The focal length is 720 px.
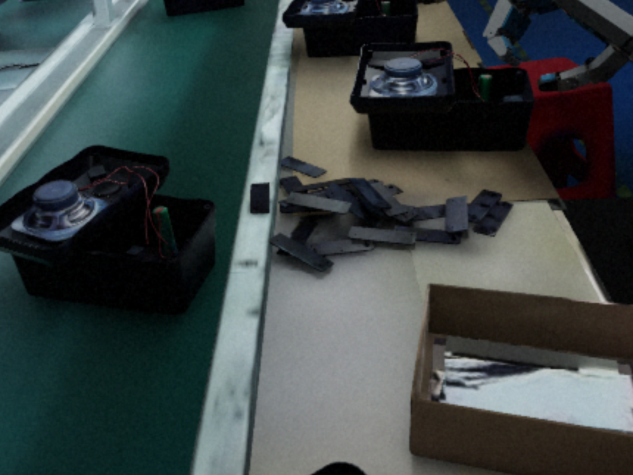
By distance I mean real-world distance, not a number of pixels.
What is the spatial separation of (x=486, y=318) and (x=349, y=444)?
20.2 centimetres

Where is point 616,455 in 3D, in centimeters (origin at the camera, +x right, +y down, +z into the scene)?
(22.6, 16.6, 63.4)

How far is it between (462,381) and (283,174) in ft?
1.70

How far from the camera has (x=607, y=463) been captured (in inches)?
25.23

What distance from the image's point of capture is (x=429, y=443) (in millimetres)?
674

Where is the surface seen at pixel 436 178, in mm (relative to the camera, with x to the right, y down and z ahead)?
(169, -91, 1106)

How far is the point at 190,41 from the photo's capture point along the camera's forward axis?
1782 millimetres

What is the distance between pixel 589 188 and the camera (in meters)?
2.22

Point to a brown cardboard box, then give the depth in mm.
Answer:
(613, 327), 767 mm

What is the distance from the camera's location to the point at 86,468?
0.68 metres

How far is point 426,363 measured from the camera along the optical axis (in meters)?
0.78

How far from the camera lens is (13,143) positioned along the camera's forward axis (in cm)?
123.6

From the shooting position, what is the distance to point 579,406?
69.5 centimetres
